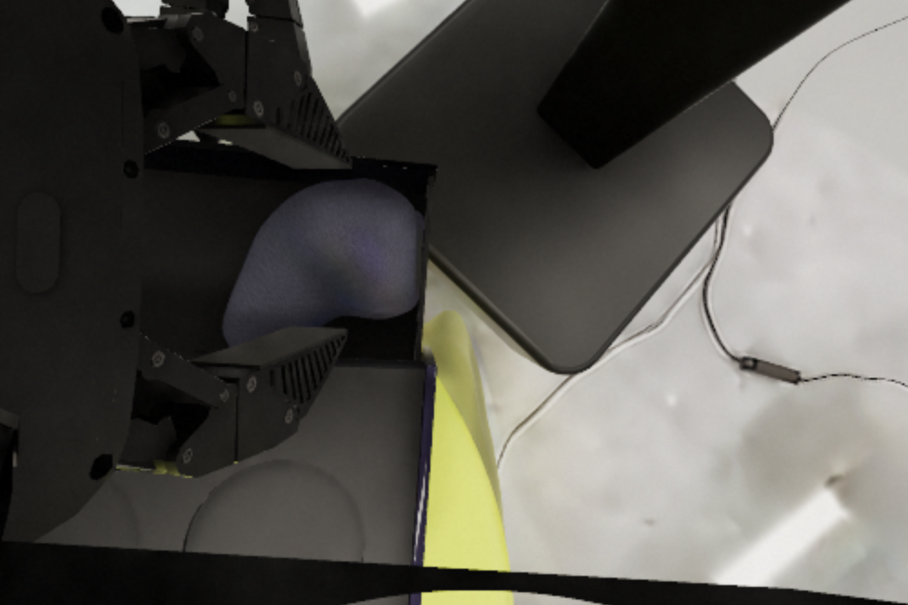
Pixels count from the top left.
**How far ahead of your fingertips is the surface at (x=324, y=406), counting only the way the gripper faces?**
1.4 cm

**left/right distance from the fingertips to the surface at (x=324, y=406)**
0.9 cm left

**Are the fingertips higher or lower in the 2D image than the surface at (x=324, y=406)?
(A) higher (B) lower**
A

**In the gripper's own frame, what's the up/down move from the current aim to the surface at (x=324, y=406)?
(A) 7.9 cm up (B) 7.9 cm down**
B

